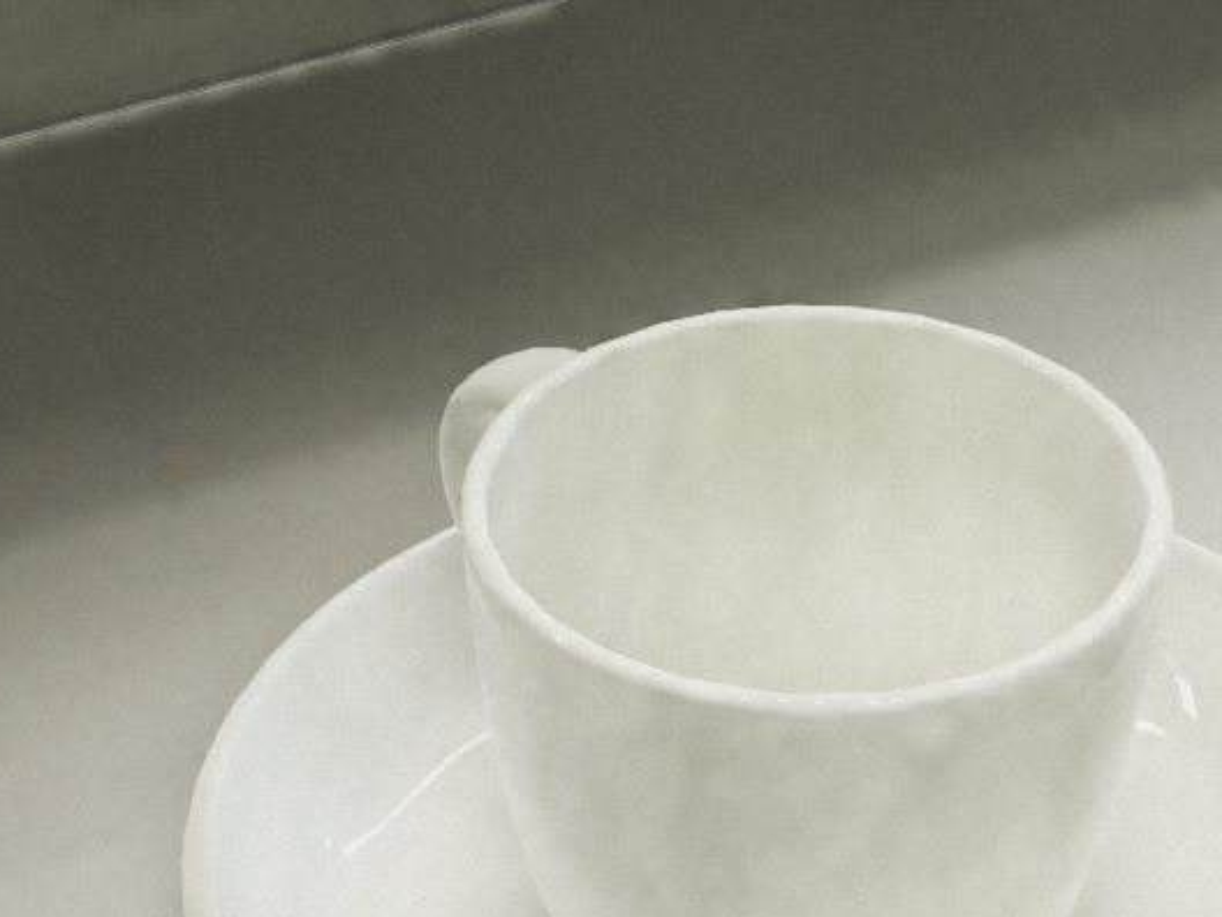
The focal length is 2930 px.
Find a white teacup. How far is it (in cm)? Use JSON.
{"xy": [836, 714], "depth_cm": 23.4}
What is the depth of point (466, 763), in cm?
30.9
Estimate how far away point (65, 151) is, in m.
0.43
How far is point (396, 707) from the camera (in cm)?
31.0
